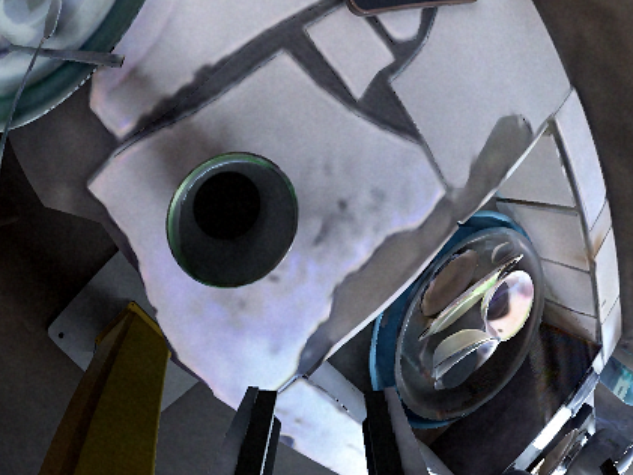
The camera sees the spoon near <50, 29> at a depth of 16.7 centimeters.
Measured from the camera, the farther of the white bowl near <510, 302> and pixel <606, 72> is the white bowl near <510, 302>.
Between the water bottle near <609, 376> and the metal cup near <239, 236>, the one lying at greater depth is the water bottle.
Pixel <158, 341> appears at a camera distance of 82.5 centimeters.
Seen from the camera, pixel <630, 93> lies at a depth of 28.2 centimeters.
